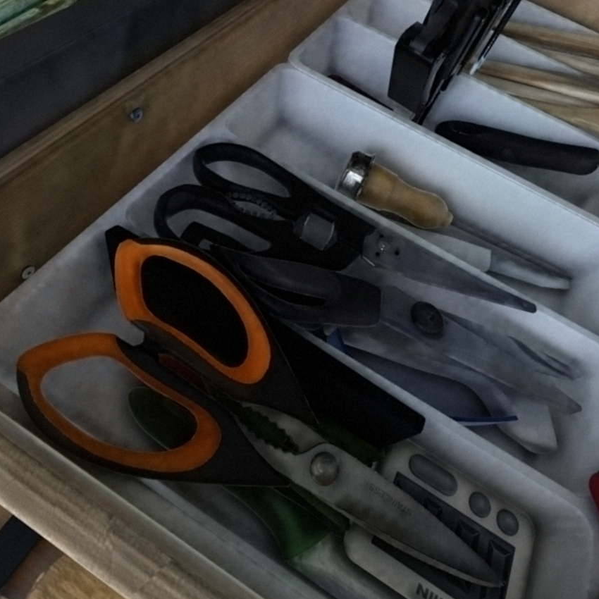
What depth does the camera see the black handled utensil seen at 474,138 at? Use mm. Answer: 333 millimetres
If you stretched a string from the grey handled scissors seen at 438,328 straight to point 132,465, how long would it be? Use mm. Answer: 152 millimetres
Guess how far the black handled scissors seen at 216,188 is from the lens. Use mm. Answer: 213 millimetres
